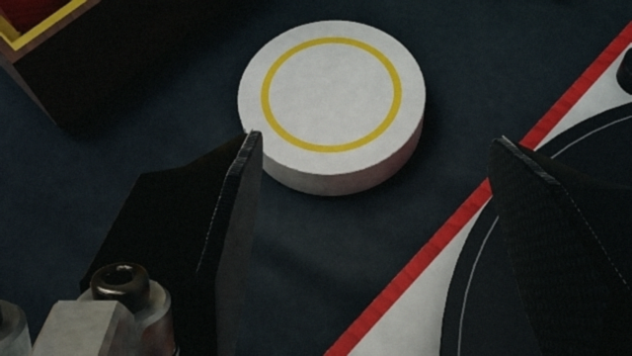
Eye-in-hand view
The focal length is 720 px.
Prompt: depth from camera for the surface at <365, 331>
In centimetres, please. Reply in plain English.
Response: It's 20.3 centimeters away.

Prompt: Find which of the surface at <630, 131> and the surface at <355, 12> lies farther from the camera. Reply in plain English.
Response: It's the surface at <355, 12>.

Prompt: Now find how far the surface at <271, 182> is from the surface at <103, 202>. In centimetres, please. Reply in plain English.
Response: It comes to 6.8 centimeters.

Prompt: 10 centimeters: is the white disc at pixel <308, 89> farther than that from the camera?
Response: Yes

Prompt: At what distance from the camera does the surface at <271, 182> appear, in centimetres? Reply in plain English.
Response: Close to 28.0 centimeters.

